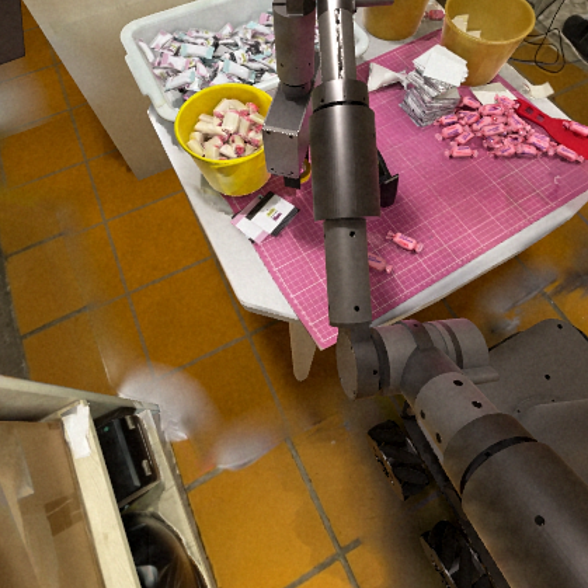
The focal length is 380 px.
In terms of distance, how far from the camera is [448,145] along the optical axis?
669mm

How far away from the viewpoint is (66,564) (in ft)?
2.100

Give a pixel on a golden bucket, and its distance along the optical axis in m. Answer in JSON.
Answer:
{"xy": [497, 37], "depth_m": 0.706}

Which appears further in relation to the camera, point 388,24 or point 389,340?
point 388,24

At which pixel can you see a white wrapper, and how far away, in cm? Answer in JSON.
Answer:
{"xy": [438, 70], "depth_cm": 62.5}

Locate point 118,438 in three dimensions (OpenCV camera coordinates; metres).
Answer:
(-0.409, 0.330, 0.962)

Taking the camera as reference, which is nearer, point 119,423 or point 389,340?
point 389,340

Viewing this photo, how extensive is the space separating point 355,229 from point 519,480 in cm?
19.6

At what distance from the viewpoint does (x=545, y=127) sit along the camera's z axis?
0.669 m

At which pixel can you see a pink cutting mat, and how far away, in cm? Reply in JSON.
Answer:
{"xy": [505, 192], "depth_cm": 63.4}

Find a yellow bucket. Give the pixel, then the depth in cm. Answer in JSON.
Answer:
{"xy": [251, 178], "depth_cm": 59.6}

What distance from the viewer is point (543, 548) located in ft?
0.638

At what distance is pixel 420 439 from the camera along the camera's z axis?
1.044 m

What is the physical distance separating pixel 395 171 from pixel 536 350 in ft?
2.099

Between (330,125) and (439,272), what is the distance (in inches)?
14.36

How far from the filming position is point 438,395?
11.33 inches

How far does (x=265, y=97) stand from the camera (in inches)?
22.26

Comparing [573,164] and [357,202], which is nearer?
[357,202]

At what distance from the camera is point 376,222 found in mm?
621

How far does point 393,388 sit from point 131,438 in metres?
0.848

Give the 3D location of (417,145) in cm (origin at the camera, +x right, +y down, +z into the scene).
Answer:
(22.9, -27.6, 67.0)
